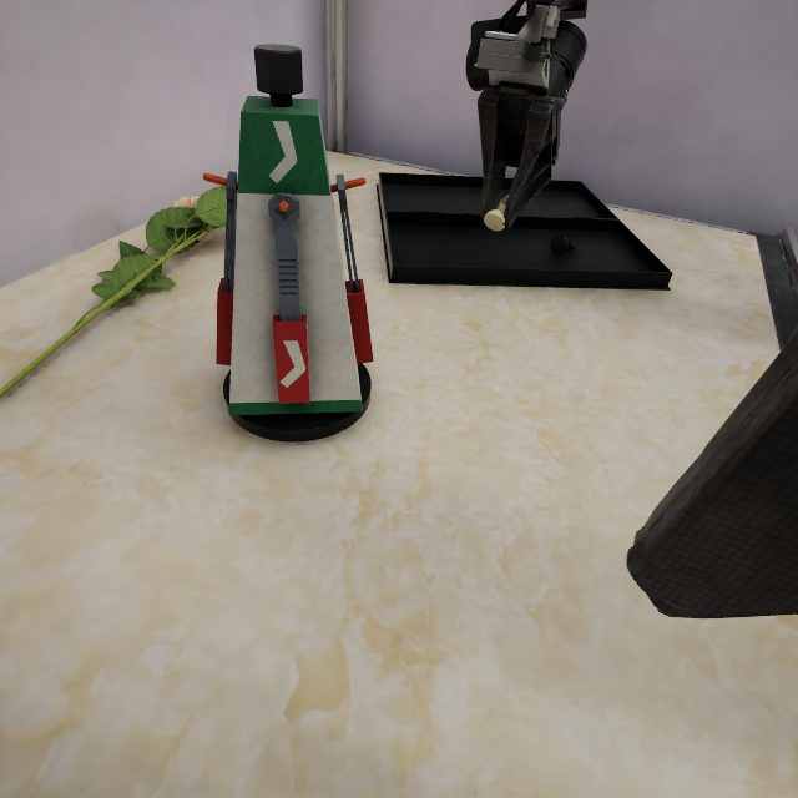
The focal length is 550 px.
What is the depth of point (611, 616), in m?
0.303
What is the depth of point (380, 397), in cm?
43.8
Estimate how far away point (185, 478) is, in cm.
35.9
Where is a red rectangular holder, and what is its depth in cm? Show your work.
Pixel: (291, 390)
Edge pixels: (275, 359), (309, 358)
Apparent size = sqrt((309 - 275)^2 + (359 - 358)^2) = 34 px
Physical size: about 2.1 cm
Depth = focal length * physical size / apparent size = 550 * 2.1 / 34 = 34.0 cm
